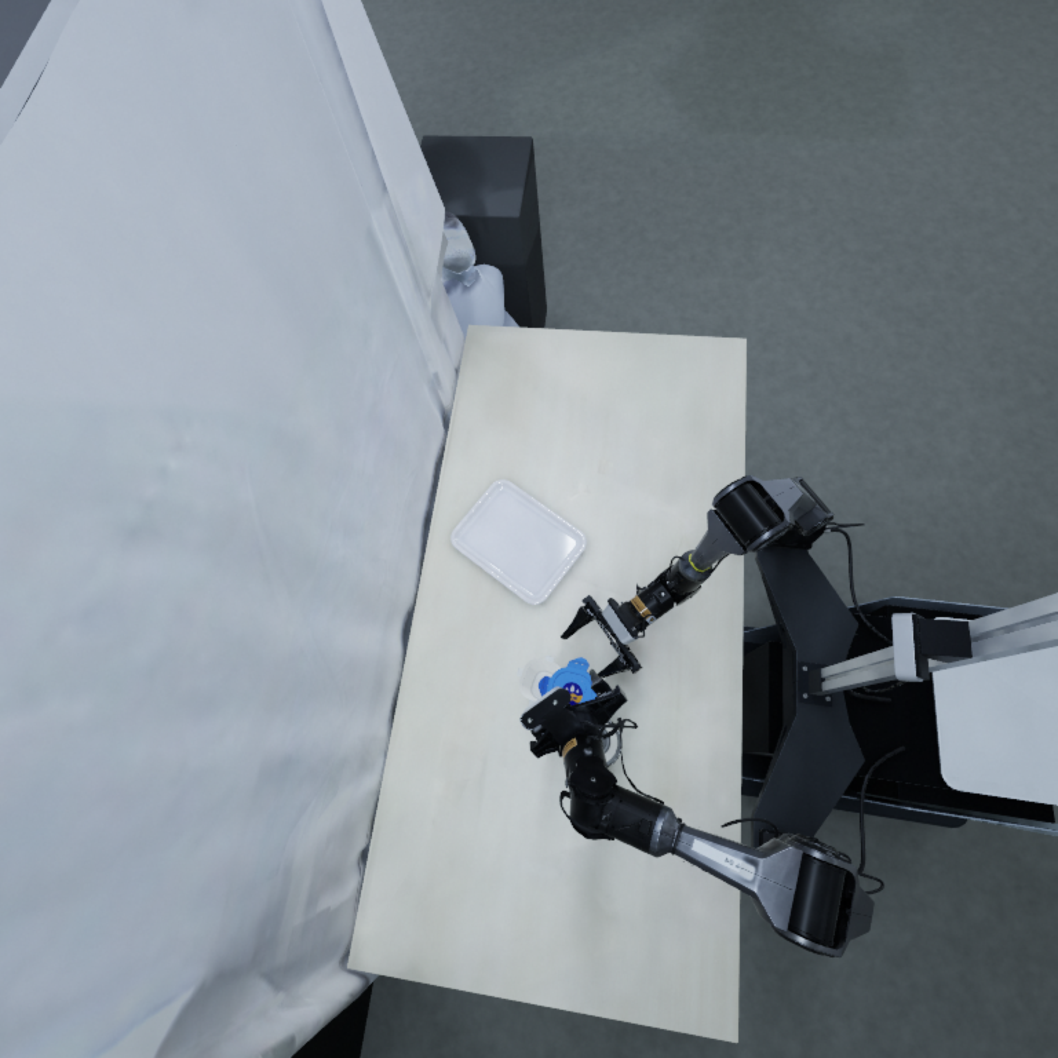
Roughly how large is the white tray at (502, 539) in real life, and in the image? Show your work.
Real size ≈ 25.6 cm
Edges: (474, 506), (564, 575)
Size in the image = sqrt((564 - 474)^2 + (575 - 506)^2) = 113 px
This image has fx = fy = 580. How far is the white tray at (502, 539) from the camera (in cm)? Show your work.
Depth = focal length * real size / size in the image = 580 * 25.6 / 113 = 131.4 cm
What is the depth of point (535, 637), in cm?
120.1
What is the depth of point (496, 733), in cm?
114.7
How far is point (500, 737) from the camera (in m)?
1.14
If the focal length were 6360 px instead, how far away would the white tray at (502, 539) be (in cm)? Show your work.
Depth = focal length * real size / size in the image = 6360 * 25.6 / 113 = 1440.8 cm
